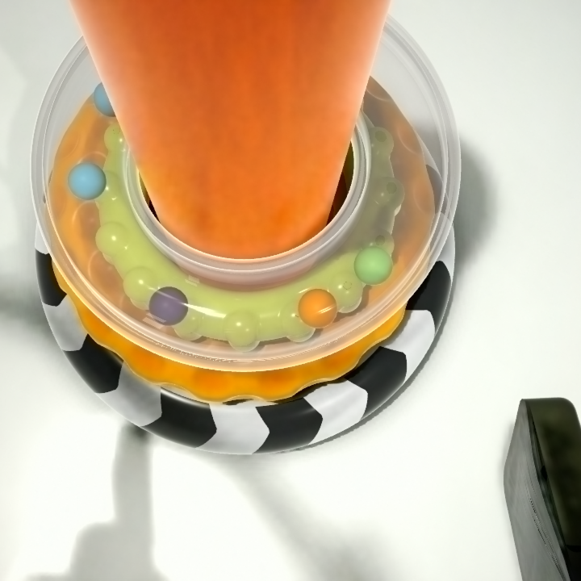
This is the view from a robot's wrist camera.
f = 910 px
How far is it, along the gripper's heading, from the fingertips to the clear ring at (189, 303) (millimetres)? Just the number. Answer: 18
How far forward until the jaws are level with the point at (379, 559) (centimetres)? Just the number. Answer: 2.4
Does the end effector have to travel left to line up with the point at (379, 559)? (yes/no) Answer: no
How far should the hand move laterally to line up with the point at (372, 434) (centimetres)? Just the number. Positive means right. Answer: 3.2
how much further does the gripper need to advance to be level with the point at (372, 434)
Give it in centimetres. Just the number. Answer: 5.0
